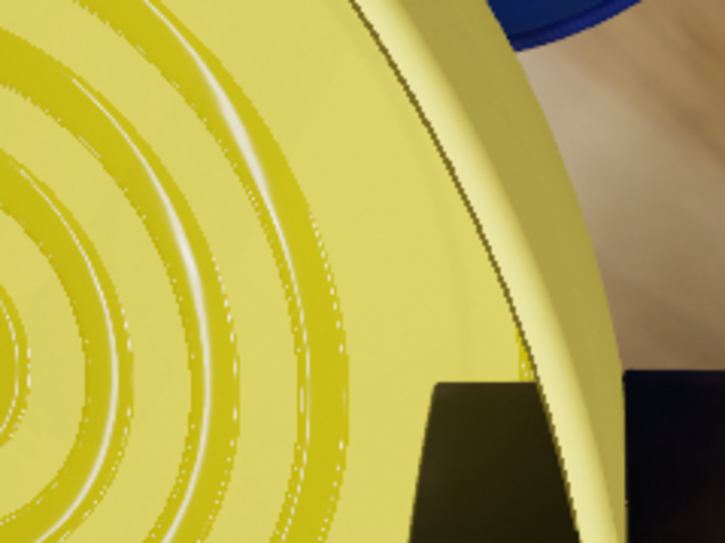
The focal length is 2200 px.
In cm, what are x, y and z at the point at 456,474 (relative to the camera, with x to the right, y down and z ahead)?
(0.4, 0.9, 10.0)

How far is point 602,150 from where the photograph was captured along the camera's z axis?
0.30 meters

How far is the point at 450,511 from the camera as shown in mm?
96

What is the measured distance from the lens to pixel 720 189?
0.30 meters

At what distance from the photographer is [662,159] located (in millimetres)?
302

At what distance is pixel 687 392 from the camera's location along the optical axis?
0.350ft

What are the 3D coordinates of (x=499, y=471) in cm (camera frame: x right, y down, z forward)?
(0.6, 0.9, 10.0)

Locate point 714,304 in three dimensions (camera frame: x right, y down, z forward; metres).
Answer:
(0.049, 0.005, 0.306)

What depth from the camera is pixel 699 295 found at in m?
0.31

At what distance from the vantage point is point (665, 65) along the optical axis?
29.8cm

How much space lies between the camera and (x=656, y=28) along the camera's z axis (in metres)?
0.30

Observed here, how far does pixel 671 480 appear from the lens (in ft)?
0.32
